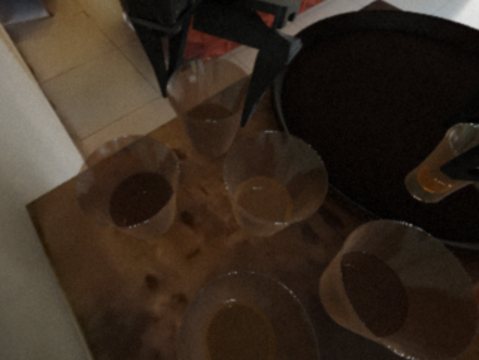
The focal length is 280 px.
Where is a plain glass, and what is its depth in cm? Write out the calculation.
Location: (123, 174)
Edges: (115, 228), (146, 136)
Size in pixels = √((146 - 115)² + (228 - 136)²) = 97 px
Physical size ≈ 8.3 cm
Distance from the camera = focal length · physical size / size in pixels = 280 · 8.3 / 97 = 24.0 cm
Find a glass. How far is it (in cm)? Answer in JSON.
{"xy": [240, 319], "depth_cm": 21.5}
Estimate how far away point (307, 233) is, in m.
0.268
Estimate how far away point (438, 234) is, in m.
0.262
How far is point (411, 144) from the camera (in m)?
0.315
